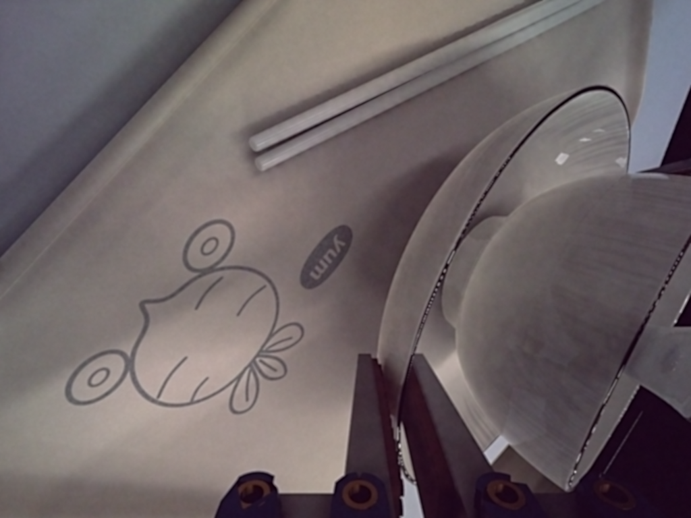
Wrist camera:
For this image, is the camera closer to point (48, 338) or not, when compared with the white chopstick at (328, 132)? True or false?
true
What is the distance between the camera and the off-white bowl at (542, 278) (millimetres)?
109
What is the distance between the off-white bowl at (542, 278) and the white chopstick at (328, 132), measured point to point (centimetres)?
7.9
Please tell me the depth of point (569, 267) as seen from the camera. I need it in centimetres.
10.5
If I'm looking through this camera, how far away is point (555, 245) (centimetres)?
11.1
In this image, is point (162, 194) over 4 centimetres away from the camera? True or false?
true
